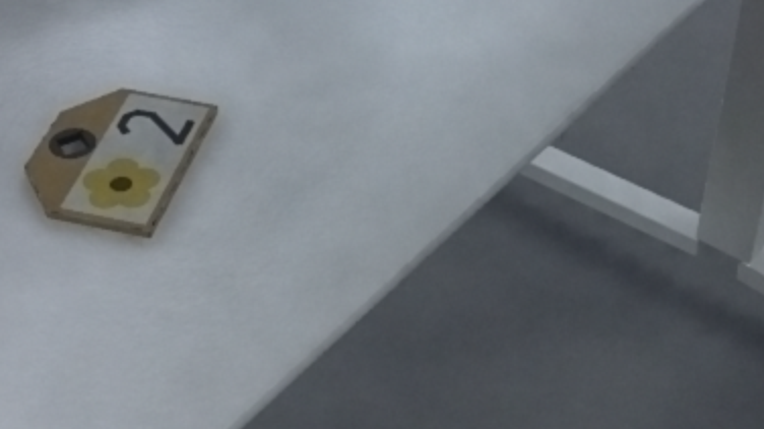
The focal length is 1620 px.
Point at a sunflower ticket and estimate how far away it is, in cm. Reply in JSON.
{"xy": [122, 155], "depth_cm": 44.5}
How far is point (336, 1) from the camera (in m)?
0.510
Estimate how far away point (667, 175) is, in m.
1.636
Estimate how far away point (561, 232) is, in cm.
156.8
